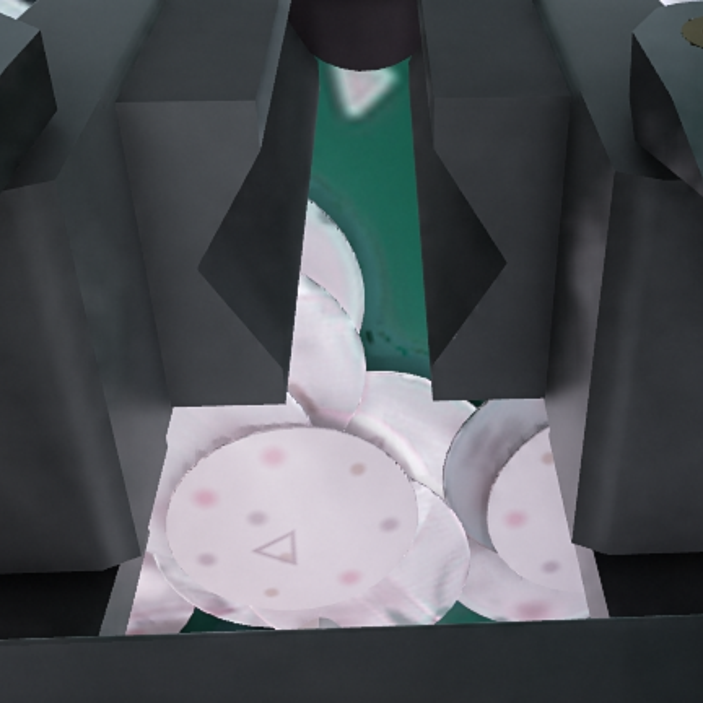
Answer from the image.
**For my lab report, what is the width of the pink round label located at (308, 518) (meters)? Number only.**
0.050

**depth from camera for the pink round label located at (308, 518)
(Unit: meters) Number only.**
0.206

